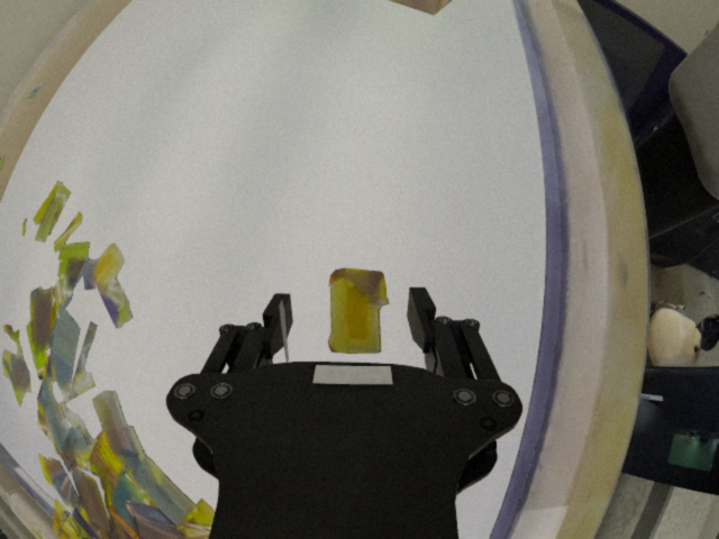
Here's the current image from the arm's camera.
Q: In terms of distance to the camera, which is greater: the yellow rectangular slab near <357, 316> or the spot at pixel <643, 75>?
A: The spot at pixel <643, 75>.
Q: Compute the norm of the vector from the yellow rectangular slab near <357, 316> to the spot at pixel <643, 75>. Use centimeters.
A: Estimated: 116.8 centimeters.
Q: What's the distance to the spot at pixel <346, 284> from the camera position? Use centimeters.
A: It's about 15.4 centimeters away.
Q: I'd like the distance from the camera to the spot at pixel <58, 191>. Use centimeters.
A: The depth is 17.4 centimeters.
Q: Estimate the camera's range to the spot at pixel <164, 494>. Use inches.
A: About 4.9 inches.
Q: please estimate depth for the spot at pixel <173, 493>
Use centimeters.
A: About 12.4 centimeters from the camera.
